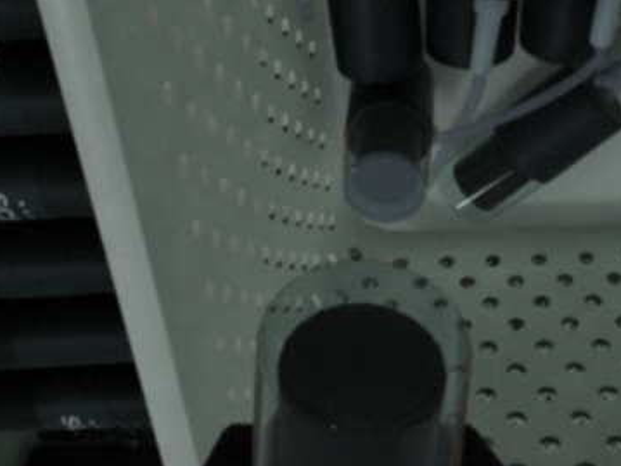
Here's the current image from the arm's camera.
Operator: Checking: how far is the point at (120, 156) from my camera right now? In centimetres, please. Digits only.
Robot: 18.5
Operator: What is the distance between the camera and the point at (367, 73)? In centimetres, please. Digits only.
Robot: 25.1
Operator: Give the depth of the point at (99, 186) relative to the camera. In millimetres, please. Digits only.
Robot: 188
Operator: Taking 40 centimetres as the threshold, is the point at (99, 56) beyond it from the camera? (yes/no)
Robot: No.
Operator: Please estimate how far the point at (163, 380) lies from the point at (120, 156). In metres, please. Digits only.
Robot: 0.051
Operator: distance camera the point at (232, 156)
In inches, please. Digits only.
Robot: 8.9
